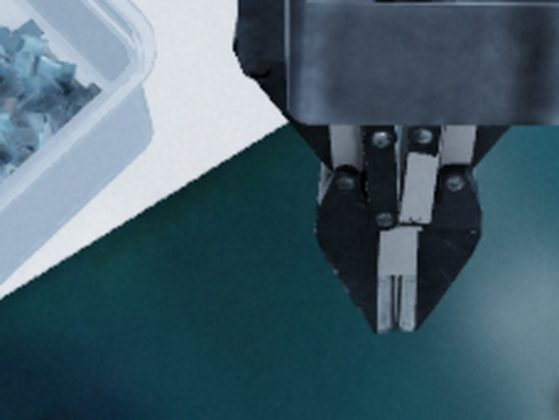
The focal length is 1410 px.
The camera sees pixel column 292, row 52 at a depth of nine inches.
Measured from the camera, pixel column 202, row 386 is twenty-two inches away.
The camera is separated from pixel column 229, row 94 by twenty-three inches.
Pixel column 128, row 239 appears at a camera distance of twenty-three inches.
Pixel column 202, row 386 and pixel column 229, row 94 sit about five inches from each other.
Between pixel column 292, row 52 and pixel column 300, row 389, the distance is fourteen inches.
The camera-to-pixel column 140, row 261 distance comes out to twenty-three inches.
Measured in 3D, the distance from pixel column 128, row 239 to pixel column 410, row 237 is nine inches.
